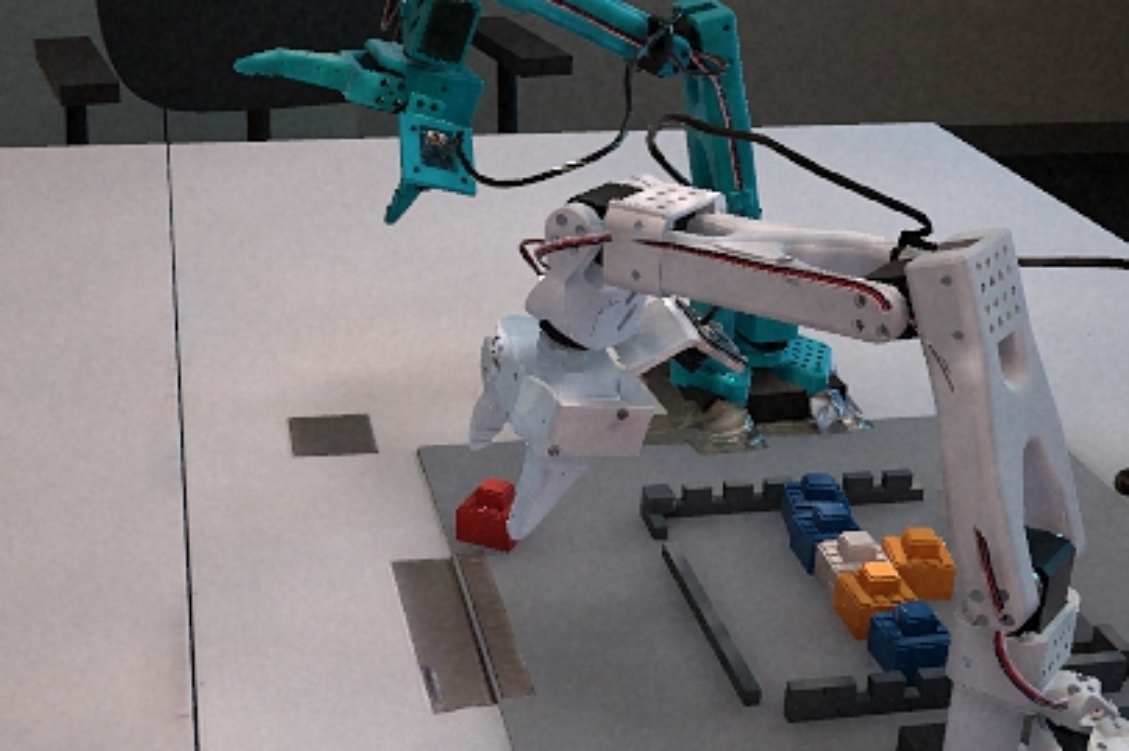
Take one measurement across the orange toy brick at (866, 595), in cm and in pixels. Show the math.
True size ~ 3.7 cm
Endpoints: (840, 616), (896, 573)
Size in pixels = sqrt((896 - 840)**2 + (616 - 573)**2) = 71 px
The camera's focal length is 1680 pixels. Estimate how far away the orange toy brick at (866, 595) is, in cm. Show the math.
Distance = focal length * true size / size in pixels = 1680 * 3.7 / 71 = 87.5 cm
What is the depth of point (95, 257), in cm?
132.6
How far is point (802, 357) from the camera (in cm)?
109.5
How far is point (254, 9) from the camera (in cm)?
235.8
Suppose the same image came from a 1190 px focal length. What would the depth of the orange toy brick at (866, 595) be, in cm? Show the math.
Distance = focal length * true size / size in pixels = 1190 * 3.7 / 71 = 62.0 cm
